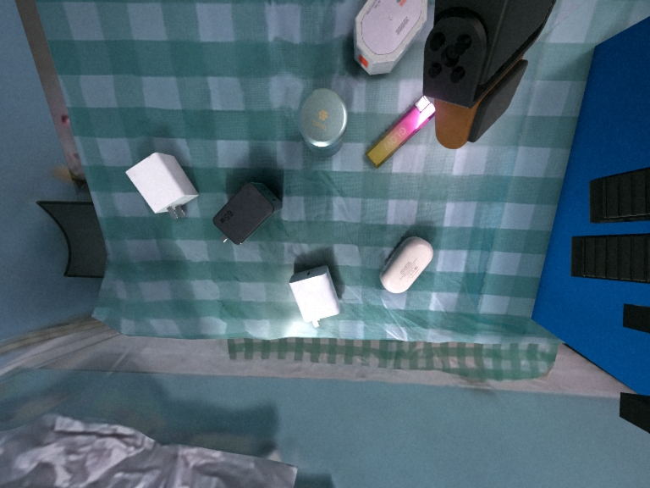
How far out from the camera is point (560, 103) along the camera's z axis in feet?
0.671

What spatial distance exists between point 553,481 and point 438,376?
0.294 metres

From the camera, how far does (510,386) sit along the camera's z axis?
68.7cm

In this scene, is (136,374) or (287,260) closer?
(287,260)

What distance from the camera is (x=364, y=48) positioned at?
0.592 feet

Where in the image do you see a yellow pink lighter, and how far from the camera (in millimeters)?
(377, 158), 217 millimeters

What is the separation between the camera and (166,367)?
730 millimetres

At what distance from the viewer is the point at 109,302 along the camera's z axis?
0.295 meters

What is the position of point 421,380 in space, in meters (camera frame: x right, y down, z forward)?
(0.348, 0.495, 0.701)

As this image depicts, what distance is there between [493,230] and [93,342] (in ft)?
4.396

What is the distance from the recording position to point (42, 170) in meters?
0.831

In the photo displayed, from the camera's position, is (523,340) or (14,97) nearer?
(523,340)

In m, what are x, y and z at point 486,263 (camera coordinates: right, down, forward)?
(0.212, 0.025, 0.255)

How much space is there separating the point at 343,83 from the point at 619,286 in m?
0.335

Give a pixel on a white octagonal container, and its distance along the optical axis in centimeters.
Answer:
[380,51], 18.0 centimeters

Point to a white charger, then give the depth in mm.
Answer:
[311,286], 242 mm

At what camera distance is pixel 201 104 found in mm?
218

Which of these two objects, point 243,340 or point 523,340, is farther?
point 243,340

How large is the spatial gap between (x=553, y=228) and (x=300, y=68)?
35.0cm

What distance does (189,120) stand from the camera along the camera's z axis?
22.2cm
